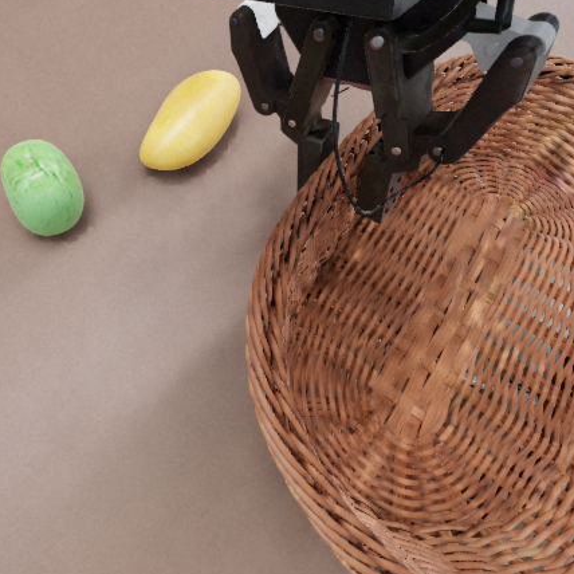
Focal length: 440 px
### Work out how far the green fruit @ (43, 204) is from the camera's viewpoint. Give it in cm.
Roughly 29.3 cm from the viewpoint.

### Would the yellow mango @ (193, 114) be more than 20 cm from the camera in this shot? Reply YES or NO.
YES

### Which is nearer in depth, the point at (373, 490) or the point at (172, 394)?
The point at (373, 490) is in front.

